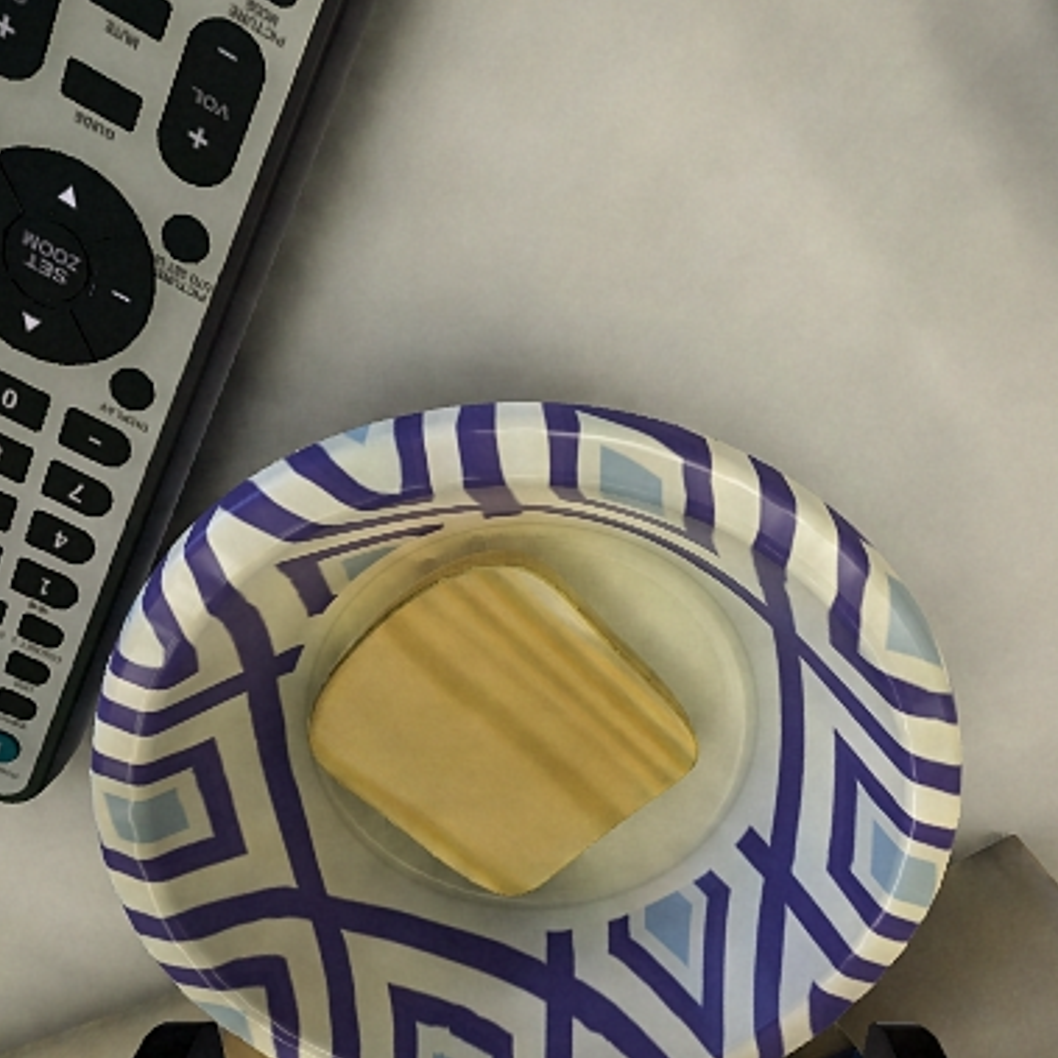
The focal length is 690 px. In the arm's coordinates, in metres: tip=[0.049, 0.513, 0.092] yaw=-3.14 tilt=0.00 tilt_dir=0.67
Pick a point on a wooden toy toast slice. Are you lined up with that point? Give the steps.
Wooden toy toast slice: at (436, 710)
Where the gripper would land: (540, 758)
Gap right in the picture: about -0.021 m
Gap up in the picture: about 0.012 m
Picture right, in the arm's axes = (cos(yaw), sin(yaw)) = (cos(-3.14), sin(-3.14)) = (-1.000, -0.002)
Picture up, in the arm's axes = (-sin(yaw), cos(yaw)) = (0.002, -1.000)
Move = gap right * picture right + gap up * picture up = -0.021 * (-1.000, -0.002) + 0.012 * (0.002, -1.000) = (0.021, -0.012) m
Goal = tip + move = (0.049, 0.513) + (0.021, -0.012) = (0.070, 0.501) m
Length of the move = sqrt(0.021^2 + (-0.012)^2) = 0.024 m
Lined up (within 0.02 m)? 0.024 >= 0.02, so no
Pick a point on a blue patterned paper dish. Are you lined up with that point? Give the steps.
Blue patterned paper dish: at (819, 646)
Where the gripper would land: (540, 758)
Gap right in the picture: about 0.048 m
Gap up in the picture: about 0.035 m
Picture right, in the arm's axes = (cos(yaw), sin(yaw)) = (cos(-3.14), sin(-3.14)) = (-1.000, -0.002)
Picture up, in the arm's axes = (-sin(yaw), cos(yaw)) = (0.002, -1.000)
Move = gap right * picture right + gap up * picture up = 0.048 * (-1.000, -0.002) + 0.035 * (0.002, -1.000) = (-0.048, -0.035) m
Goal = tip + move = (0.049, 0.513) + (-0.048, -0.035) = (0.001, 0.478) m
Length of the move = sqrt((-0.048)^2 + (-0.035)^2) = 0.059 m
Lined up (within 0.02 m)? 0.059 >= 0.02, so no
